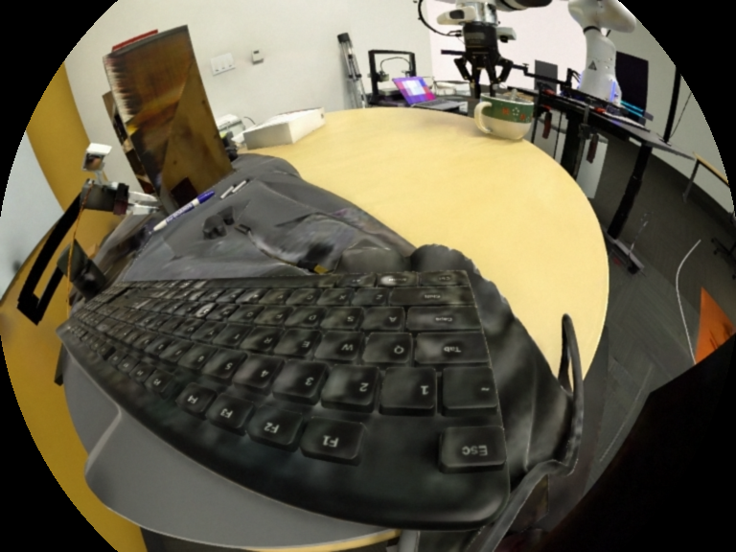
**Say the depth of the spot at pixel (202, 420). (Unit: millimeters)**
The distance between the lens and the spot at pixel (202, 420) is 68 mm.

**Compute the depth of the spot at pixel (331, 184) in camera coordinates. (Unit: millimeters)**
The spot at pixel (331, 184) lies at roughly 347 mm from the camera.

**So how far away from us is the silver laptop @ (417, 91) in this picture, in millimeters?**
The silver laptop @ (417, 91) is at a depth of 1442 mm.

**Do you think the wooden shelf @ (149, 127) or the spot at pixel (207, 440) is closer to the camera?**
Of the wooden shelf @ (149, 127) and the spot at pixel (207, 440), the one in front from the camera's view is the spot at pixel (207, 440).

